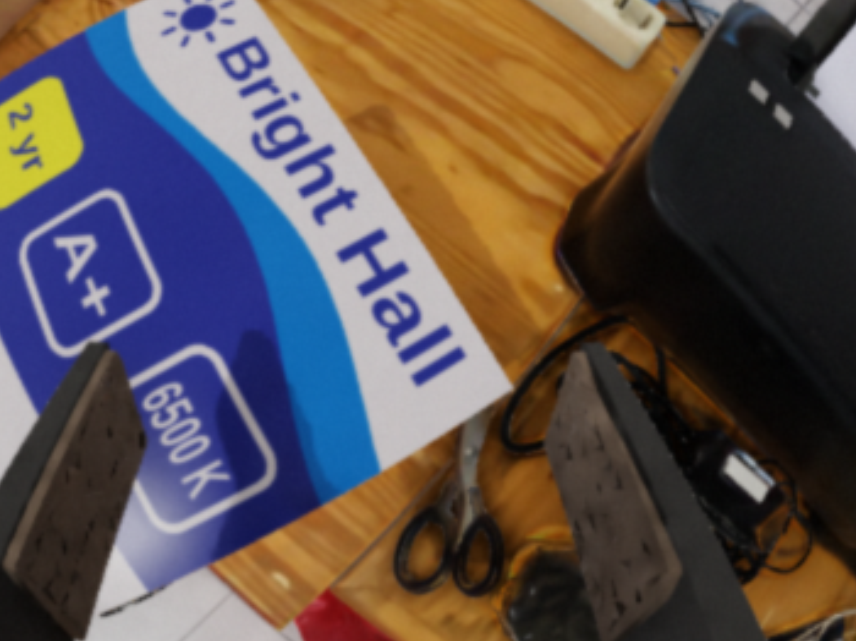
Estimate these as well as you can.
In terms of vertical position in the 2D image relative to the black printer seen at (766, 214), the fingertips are further down.
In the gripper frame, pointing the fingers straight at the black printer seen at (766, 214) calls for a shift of 21.6 centimetres to the right and 2.0 centimetres down.
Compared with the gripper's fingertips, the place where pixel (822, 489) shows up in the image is lower.
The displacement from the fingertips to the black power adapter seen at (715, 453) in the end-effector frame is 21.8 centimetres to the right, 15.9 centimetres down and 10.1 centimetres forward.
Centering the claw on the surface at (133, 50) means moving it 7.4 centimetres to the left and 5.0 centimetres up.
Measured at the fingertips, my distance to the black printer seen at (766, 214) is 25.8 centimetres.
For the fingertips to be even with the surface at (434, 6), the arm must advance 38.5 centimetres.
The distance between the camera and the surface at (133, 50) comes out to 16.6 centimetres.
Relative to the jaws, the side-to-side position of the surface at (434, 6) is 6.6 centimetres to the right.
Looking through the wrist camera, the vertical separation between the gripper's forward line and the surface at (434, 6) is 4.7 centimetres up.
